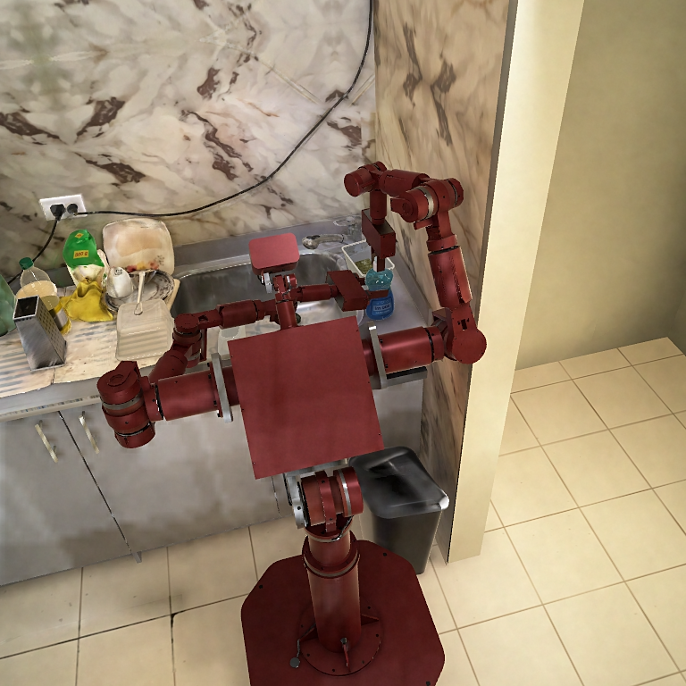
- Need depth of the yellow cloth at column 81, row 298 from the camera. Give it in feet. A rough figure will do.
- About 7 feet.
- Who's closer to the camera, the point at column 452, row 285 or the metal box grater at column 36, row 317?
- The point at column 452, row 285.
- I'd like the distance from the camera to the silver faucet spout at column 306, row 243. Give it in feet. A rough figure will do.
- About 7 feet.
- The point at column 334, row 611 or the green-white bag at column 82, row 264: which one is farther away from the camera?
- The green-white bag at column 82, row 264.
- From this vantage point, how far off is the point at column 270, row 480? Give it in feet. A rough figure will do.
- About 7 feet.
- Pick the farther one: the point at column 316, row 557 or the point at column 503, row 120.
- The point at column 316, row 557.
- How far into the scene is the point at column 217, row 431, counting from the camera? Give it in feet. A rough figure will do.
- About 7 feet.
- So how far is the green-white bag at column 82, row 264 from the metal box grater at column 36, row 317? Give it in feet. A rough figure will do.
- About 1 foot.
